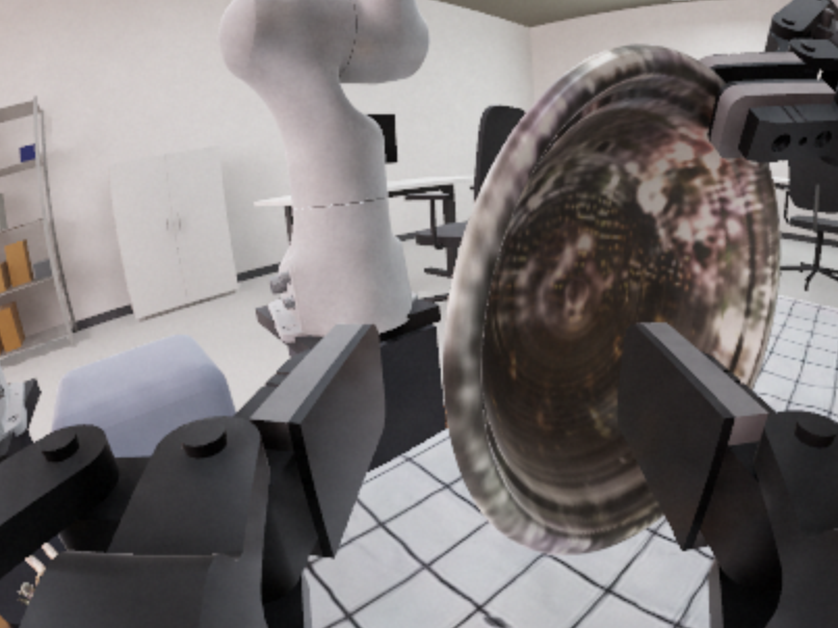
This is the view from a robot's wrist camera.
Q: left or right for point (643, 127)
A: Right
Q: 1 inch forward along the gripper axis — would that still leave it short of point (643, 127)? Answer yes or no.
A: Yes
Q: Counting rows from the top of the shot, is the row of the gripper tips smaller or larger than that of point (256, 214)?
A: Larger
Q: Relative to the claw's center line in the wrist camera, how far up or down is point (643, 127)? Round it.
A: Up: 2 inches
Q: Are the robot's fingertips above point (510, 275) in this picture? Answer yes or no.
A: No
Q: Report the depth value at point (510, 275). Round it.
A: 5 inches
